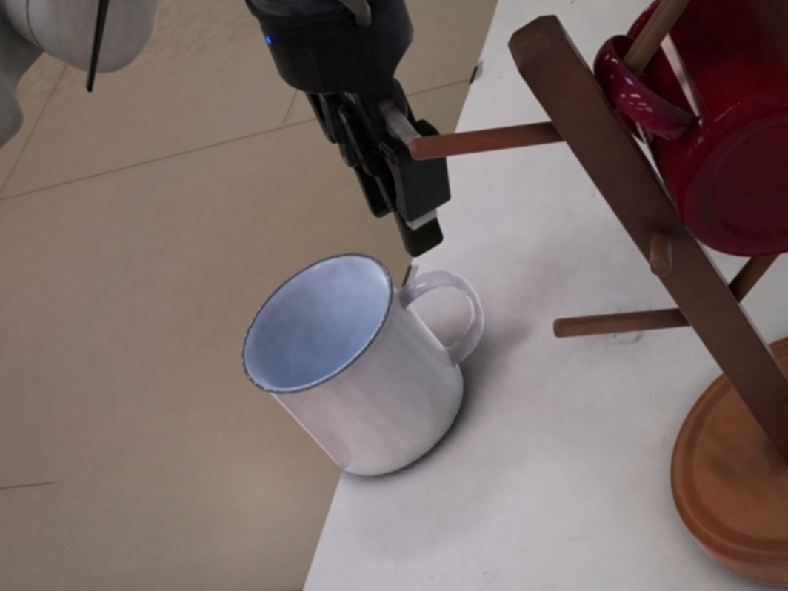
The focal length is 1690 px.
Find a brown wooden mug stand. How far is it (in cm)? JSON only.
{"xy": [729, 509], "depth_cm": 86.3}
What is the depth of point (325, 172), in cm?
229.8
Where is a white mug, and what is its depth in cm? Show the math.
Pixel: (375, 397)
Endpoints: (297, 272), (453, 421)
Size in the image = sqrt((453 - 297)^2 + (421 - 272)^2) = 216 px
Real size ≈ 13.6 cm
Distance = focal length * real size / size in the image = 1690 * 13.6 / 216 = 106.4 cm
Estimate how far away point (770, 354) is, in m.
0.81
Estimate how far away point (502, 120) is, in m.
1.22
